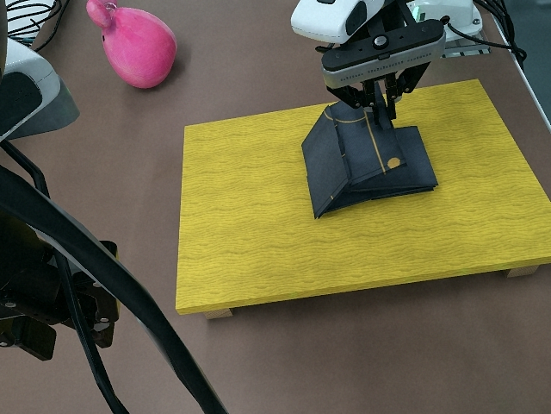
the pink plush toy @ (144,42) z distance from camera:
0.965 m
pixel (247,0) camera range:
1.228 m
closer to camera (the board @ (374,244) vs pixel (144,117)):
the board @ (374,244)
